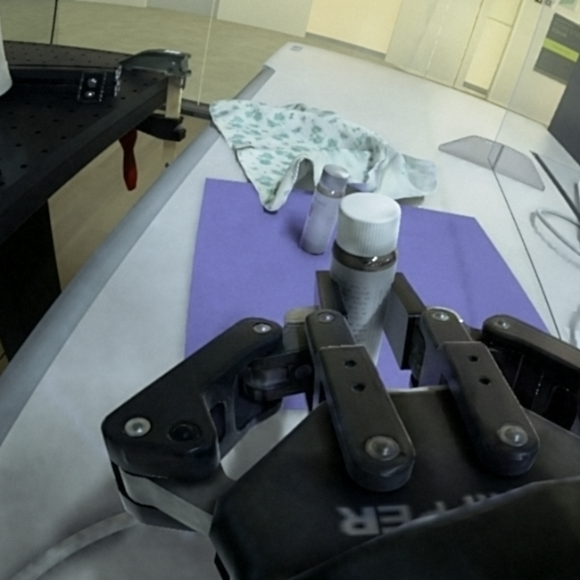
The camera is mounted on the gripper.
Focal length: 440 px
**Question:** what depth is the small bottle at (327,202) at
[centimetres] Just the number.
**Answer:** 33.8

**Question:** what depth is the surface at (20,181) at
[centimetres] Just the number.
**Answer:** 28.7

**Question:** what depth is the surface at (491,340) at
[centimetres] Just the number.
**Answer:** 11.9

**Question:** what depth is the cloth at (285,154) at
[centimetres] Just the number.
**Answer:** 51.0

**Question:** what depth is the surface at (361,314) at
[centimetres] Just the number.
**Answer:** 15.8

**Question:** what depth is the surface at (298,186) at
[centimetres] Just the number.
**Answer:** 46.5

